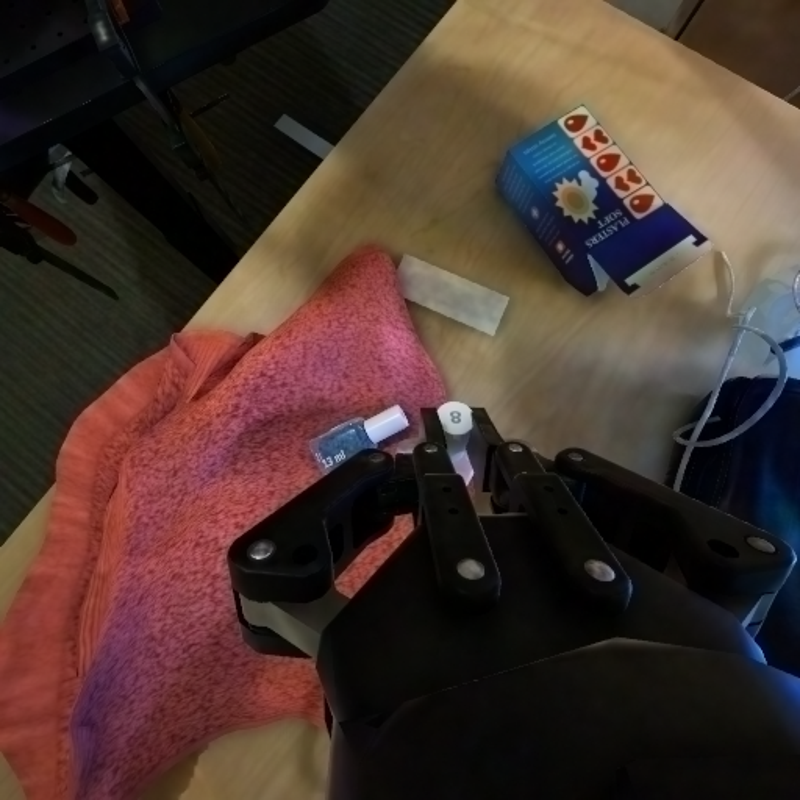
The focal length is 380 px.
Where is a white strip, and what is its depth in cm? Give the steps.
Location: (452, 300)
Endpoints: (440, 313), (457, 275)
Apparent size = √((457 − 440)² + (313 − 275)²) = 42 px
True size ≈ 3.6 cm
Distance = focal length × true size ÷ apparent size = 380 × 3.6 ÷ 42 = 32.6 cm
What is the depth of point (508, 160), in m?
0.296
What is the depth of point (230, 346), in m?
0.287
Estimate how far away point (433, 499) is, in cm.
9.5
